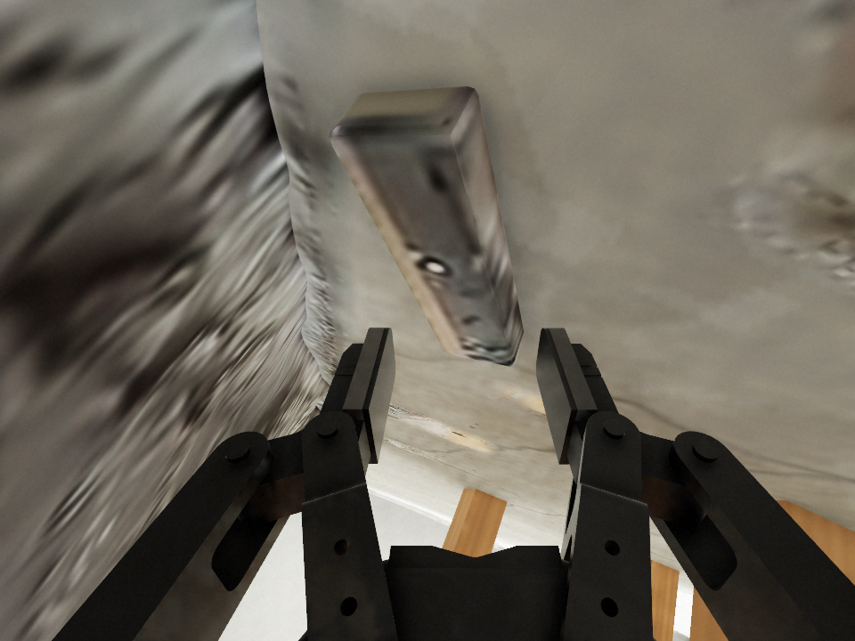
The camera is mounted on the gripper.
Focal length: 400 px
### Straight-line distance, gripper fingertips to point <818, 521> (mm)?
253 mm

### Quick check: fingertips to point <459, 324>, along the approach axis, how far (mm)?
9 mm

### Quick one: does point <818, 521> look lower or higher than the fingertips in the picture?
lower

